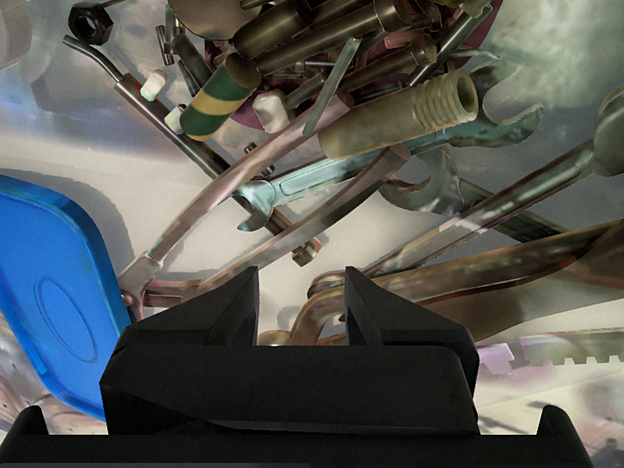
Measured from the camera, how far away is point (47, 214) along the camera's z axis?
296 millimetres

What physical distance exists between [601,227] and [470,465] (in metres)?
0.15

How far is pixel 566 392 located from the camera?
0.30 metres

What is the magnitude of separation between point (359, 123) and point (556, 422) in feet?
0.40

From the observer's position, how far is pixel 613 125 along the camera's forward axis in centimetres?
19.6

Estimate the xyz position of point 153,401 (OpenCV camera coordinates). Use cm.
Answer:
(-2.9, 3.1, 10.8)

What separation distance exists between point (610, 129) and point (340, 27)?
0.10 meters

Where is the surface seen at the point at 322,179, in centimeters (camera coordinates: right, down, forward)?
(0.5, -2.3, 24.1)

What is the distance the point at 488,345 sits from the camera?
27.3 cm

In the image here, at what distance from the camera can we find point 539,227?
238 mm

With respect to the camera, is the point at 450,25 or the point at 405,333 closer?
the point at 405,333

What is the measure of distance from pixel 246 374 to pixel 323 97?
0.357 feet

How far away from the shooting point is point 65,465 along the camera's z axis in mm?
94

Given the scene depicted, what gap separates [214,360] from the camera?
115 mm

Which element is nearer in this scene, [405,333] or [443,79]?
[405,333]

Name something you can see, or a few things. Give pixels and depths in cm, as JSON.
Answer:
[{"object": "striped battery", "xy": [195, 119], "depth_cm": 21.4}, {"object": "rusty ring wrench", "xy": [452, 271], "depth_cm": 24.8}, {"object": "beige threaded pipe", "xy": [399, 122], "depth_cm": 18.9}]

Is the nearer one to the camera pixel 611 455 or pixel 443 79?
pixel 443 79

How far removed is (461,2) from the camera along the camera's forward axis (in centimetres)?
16.6
